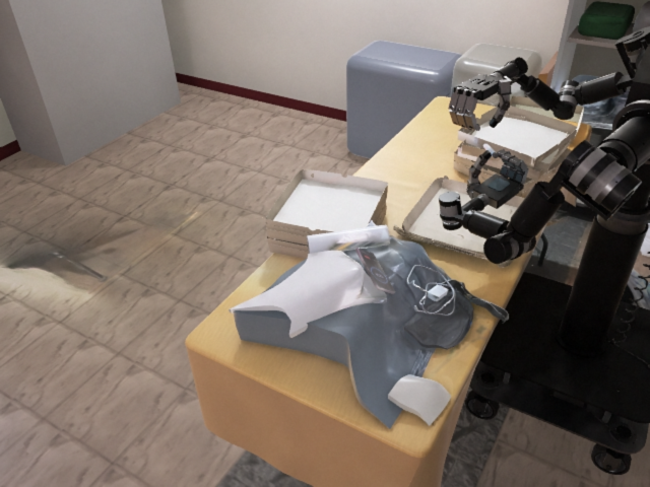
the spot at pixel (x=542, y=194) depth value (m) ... 1.4
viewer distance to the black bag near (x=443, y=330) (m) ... 1.7
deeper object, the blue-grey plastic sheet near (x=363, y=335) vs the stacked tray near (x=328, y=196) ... stacked tray
